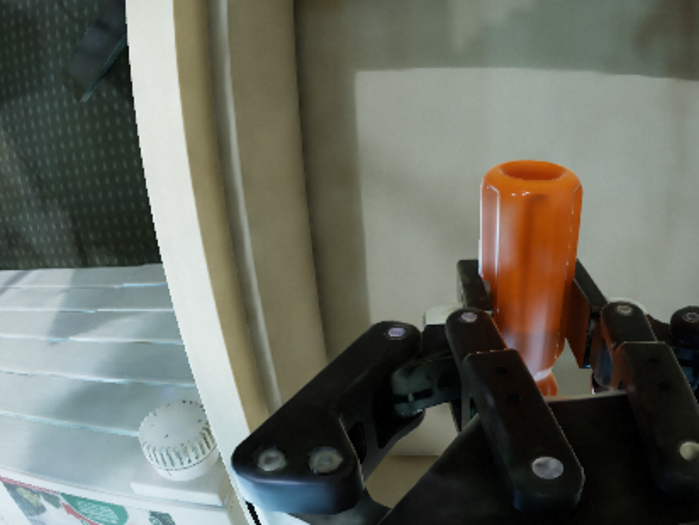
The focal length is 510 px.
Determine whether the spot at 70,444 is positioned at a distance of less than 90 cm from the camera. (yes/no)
yes
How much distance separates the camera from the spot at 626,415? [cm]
The camera is 8.4 cm from the spot at 626,415.
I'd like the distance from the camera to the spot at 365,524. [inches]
Somewhere near 3.1 in.
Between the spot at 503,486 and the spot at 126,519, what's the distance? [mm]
It comes to 389 mm.
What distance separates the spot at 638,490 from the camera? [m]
Close to 0.067 m.
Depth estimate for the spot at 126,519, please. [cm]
It's about 35.3 cm away.
